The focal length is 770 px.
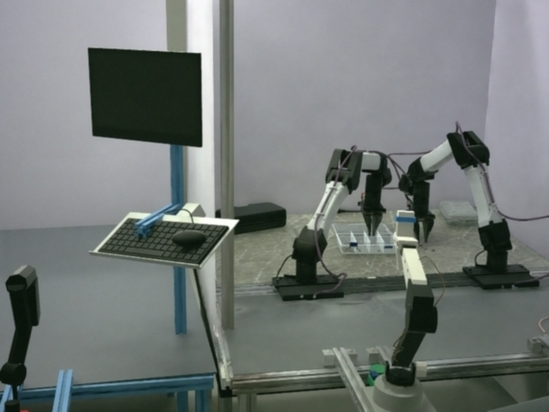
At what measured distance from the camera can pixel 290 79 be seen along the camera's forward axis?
9.546ft

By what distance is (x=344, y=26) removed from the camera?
2890 mm

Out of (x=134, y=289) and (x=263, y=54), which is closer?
(x=134, y=289)

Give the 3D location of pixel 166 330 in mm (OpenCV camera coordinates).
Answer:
(-287, 328, 2034)

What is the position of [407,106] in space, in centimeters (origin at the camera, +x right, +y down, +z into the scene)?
(52.3, -38.8, 301.5)

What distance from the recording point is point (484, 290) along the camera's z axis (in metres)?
2.303

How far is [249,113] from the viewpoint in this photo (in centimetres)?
291.6

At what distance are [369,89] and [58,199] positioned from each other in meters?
1.250

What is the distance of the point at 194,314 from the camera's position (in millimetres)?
2133

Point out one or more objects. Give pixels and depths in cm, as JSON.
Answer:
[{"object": "black case", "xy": [264, 212], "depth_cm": 283.0}]

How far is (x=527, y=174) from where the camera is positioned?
2.807 metres

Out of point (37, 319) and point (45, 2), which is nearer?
point (37, 319)

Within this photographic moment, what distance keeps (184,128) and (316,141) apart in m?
1.324

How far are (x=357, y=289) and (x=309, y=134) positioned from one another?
0.873m

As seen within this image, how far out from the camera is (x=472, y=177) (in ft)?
7.929

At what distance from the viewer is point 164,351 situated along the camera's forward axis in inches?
75.35

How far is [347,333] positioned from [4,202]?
4.846 feet

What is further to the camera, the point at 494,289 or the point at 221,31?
the point at 494,289
